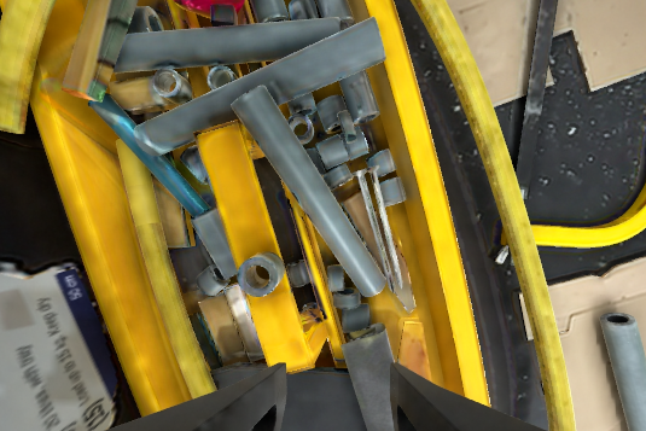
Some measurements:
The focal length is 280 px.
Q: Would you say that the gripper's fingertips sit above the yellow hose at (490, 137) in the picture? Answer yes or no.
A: No.
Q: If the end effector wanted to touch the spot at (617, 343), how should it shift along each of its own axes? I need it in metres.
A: 0.193 m right; 0.034 m down; 0.089 m forward.
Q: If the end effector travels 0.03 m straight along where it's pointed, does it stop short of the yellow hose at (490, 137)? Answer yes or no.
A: Yes.
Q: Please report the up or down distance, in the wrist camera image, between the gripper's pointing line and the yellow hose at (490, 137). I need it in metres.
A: 0.100 m up.
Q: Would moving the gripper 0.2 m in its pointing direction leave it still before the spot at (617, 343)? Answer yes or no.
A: No.
